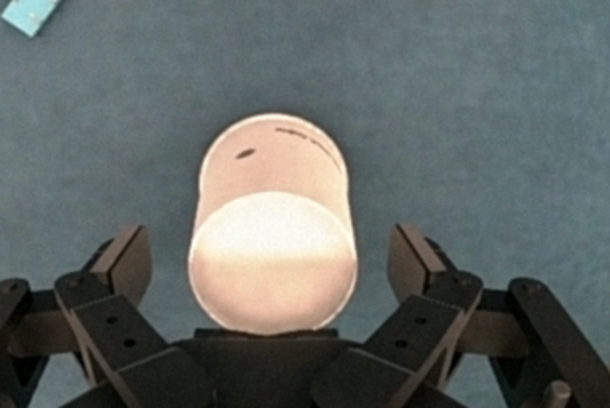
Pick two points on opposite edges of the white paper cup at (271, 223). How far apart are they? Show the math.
Real size: about 5.1 cm
Endpoints: (193, 232), (349, 215)
Size in the image = sqrt((349 - 193)^2 + (232 - 215)^2) = 157 px
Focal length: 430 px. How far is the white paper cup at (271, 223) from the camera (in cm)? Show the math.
Depth = focal length * real size / size in the image = 430 * 5.1 / 157 = 14.0 cm
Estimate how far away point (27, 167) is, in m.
0.218
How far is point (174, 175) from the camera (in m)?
0.217
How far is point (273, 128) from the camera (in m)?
0.187
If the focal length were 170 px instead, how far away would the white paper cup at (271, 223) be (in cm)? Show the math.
Depth = focal length * real size / size in the image = 170 * 5.1 / 157 = 5.5 cm
